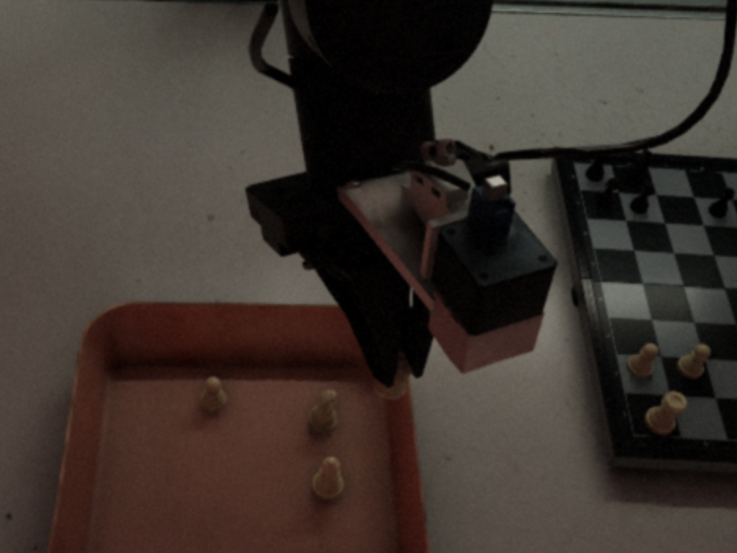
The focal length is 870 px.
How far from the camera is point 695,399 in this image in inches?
20.70

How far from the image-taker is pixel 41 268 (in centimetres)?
55.6

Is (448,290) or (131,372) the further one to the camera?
(131,372)

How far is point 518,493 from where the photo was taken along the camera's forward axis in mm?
498

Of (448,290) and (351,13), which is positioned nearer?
(351,13)

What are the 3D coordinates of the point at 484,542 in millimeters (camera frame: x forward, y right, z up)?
(477, 63, -145)

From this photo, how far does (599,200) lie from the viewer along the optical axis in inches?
24.10

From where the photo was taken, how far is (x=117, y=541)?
1.479 ft

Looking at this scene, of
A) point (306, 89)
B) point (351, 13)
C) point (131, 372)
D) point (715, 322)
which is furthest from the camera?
point (715, 322)

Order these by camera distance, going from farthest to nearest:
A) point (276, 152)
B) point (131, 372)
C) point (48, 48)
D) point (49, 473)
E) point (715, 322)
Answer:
point (48, 48) > point (276, 152) > point (715, 322) > point (131, 372) > point (49, 473)

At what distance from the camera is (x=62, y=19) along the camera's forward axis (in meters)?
0.713

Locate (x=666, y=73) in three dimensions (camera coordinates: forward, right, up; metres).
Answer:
(0.751, 0.252, 0.172)

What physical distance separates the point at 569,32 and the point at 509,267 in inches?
21.63

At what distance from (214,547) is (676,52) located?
22.78 inches

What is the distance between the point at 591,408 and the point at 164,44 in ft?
1.449

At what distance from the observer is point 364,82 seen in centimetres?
26.4

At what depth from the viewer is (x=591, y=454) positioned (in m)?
0.518

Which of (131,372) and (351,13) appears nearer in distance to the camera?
(351,13)

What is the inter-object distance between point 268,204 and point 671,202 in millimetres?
369

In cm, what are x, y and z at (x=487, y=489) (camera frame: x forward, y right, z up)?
(49.7, 6.7, -12.1)

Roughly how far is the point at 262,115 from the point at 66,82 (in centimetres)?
15.6

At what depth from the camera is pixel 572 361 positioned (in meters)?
0.558

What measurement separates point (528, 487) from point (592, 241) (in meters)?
0.181
